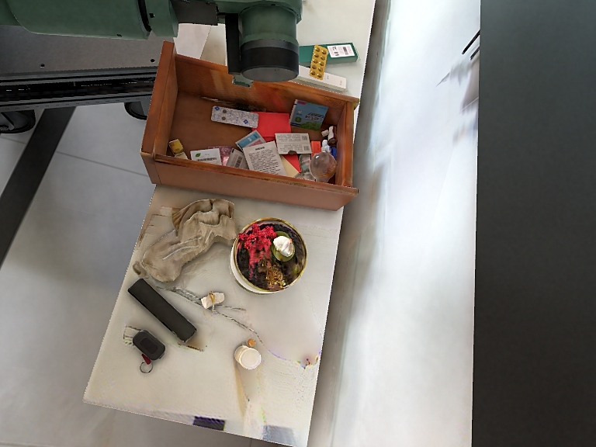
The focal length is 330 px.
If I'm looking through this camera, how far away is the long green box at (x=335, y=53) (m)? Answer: About 0.919 m.
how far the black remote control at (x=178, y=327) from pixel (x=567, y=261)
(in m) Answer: About 0.612 m, straight-line.
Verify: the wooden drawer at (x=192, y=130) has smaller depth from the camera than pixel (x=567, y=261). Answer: no
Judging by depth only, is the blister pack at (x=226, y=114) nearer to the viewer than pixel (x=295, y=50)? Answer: no
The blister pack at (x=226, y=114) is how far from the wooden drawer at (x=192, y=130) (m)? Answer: It comes to 0.088 m.
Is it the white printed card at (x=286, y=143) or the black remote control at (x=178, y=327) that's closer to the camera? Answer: I'd say the black remote control.
